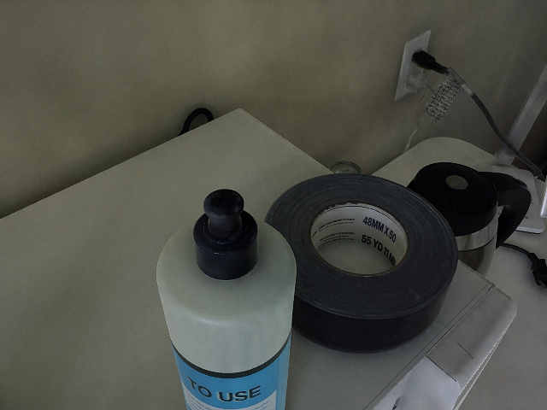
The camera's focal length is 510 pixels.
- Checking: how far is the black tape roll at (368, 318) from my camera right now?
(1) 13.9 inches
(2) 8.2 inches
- 1
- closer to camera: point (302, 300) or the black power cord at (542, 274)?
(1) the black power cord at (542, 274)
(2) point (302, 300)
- 2
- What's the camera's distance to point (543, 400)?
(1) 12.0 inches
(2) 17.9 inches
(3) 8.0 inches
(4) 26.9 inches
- 4
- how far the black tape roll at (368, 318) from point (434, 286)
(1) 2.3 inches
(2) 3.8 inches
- 1
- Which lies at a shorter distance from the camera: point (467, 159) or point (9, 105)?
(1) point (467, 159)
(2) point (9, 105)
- 2
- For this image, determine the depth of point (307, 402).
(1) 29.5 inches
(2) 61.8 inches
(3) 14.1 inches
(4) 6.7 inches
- 3
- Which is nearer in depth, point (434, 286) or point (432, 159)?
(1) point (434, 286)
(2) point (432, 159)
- 1
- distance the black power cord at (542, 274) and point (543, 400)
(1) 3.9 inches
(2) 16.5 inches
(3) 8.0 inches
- 3
